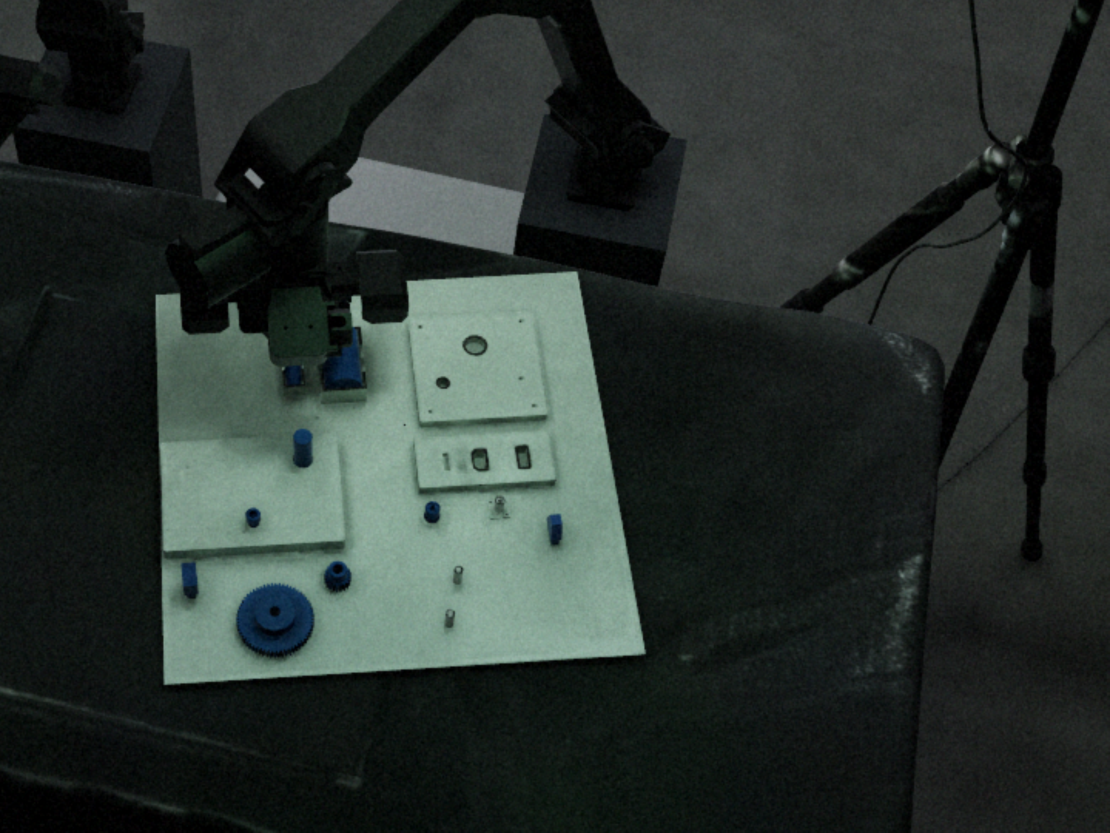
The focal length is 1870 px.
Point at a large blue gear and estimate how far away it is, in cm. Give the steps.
Pixel: (272, 613)
Edges: (236, 620), (314, 620)
Size in pixels = 314 - 236 = 78 px
Actual size ≈ 6.2 cm
Distance from the camera = focal length × actual size / size in pixels = 1870 × 6.2 / 78 = 148.6 cm
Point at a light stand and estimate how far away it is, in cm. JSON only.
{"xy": [1033, 213], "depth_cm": 156.7}
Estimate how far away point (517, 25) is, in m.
2.919
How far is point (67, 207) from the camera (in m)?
1.757
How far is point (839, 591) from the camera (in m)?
1.533
